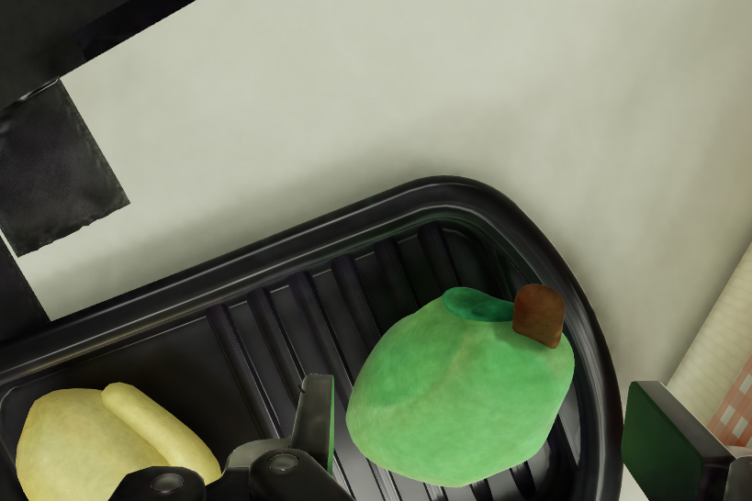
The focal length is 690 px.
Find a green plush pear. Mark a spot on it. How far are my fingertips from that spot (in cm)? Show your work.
Where the fingertips would meet: pixel (474, 399), depth ≈ 17.2 cm
Green plush pear: pixel (448, 386), depth ≈ 18.9 cm
Ahead = object depth - fingertip depth = 18.9 - 17.2 = 1.7 cm
Right of the fingertips ≈ -0.5 cm
Down from the fingertips ≈ -0.1 cm
Distance = √(ahead² + right² + down²) = √(1.7² + (-0.5)² + (-0.1)²) = 1.8 cm
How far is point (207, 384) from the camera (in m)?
0.270
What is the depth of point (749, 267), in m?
0.243
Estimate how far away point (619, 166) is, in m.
0.251
